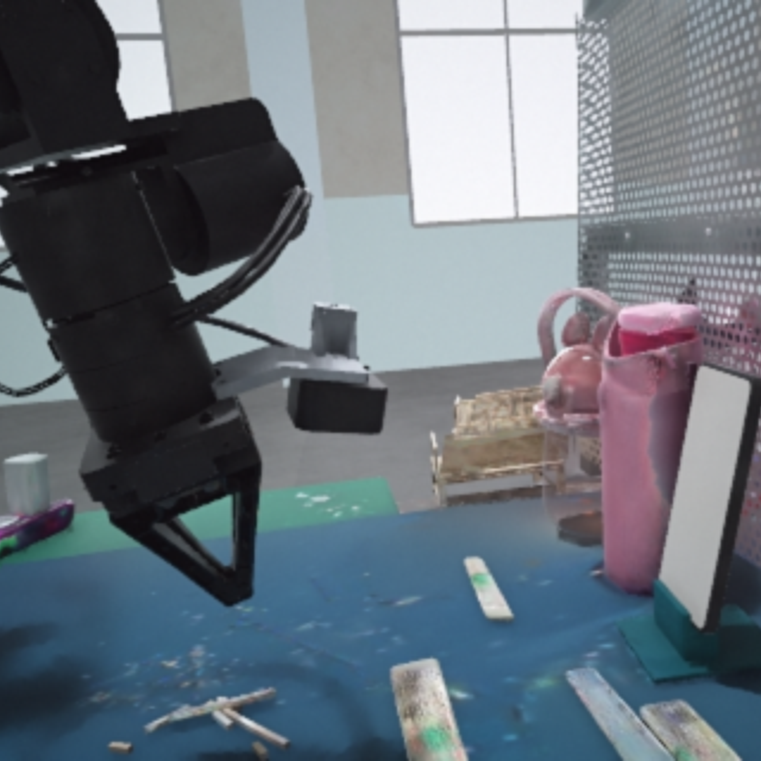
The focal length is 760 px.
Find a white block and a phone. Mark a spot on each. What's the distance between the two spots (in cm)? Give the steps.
White block: pixel (29, 495), depth ≈ 72.1 cm
Phone: pixel (733, 400), depth ≈ 42.3 cm
Difference across the image ≈ 58.3 cm
Depth difference = 72.1 − 42.3 = 29.8 cm
Straight-line distance = √(difference across the image² + depth difference²) = √(58.3² + 29.8²) = 65.5 cm
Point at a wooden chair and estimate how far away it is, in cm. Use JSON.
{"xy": [448, 481], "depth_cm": 75.6}
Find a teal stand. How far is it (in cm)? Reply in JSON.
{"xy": [736, 638], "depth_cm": 46.1}
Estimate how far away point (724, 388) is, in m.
0.436
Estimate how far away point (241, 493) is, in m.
0.347
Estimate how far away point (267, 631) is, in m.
0.516
